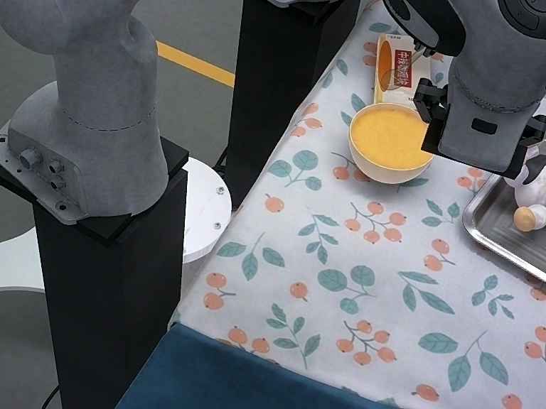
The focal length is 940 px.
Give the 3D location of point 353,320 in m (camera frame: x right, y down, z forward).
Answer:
(0.094, 0.135, 1.096)

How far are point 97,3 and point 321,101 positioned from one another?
0.51 metres

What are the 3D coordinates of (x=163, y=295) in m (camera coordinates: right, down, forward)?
(-0.159, 0.132, 1.365)

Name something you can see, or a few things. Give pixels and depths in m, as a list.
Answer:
- grey spoon (397,76): 1.287 m
- yellow soup bowl (371,142): 1.208 m

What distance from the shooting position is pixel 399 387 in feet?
3.42

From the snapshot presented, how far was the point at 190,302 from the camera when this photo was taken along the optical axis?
1.08 meters

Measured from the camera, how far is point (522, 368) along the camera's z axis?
108.0 centimetres

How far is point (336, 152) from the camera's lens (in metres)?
1.25

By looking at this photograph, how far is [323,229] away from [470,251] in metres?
0.18

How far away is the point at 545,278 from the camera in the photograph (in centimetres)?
114.0

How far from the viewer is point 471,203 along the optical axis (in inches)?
47.26

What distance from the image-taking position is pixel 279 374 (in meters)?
1.04

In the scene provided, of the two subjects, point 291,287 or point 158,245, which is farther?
point 158,245

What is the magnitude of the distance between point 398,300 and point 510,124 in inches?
14.07

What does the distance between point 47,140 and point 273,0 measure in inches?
18.56

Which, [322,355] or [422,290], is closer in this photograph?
[322,355]

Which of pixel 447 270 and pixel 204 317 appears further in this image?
pixel 447 270

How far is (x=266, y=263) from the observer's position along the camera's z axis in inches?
44.47
